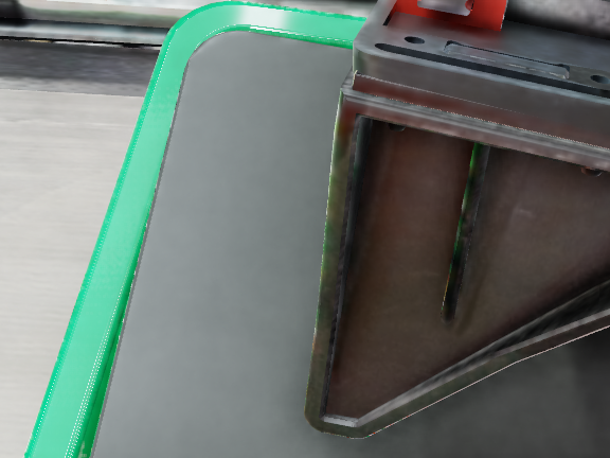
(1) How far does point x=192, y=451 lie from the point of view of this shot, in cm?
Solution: 28.7
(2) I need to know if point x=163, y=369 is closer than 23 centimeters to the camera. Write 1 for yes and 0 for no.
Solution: 0
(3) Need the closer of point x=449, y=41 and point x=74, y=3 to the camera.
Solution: point x=449, y=41
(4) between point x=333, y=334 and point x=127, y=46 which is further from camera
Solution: point x=127, y=46
